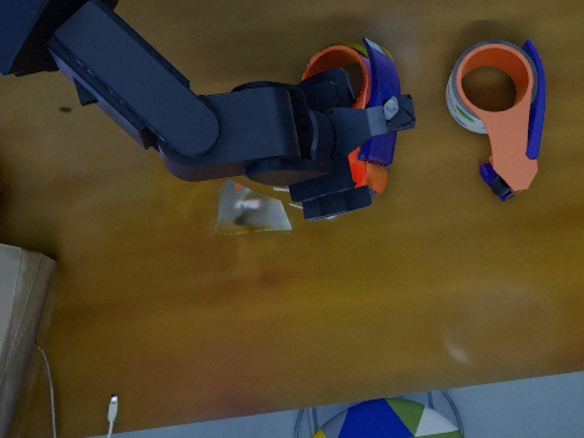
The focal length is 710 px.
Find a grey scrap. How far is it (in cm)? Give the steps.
Pixel: (236, 211)
Opposite edges: (218, 207), (283, 207)
Apparent size = 283 - 218 = 65 px
Actual size ~ 7.2 cm
Depth = focal length * actual size / apparent size = 710 * 7.2 / 65 = 78.6 cm
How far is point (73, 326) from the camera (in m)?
0.78
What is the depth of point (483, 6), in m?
0.78
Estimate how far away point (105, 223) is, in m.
0.79
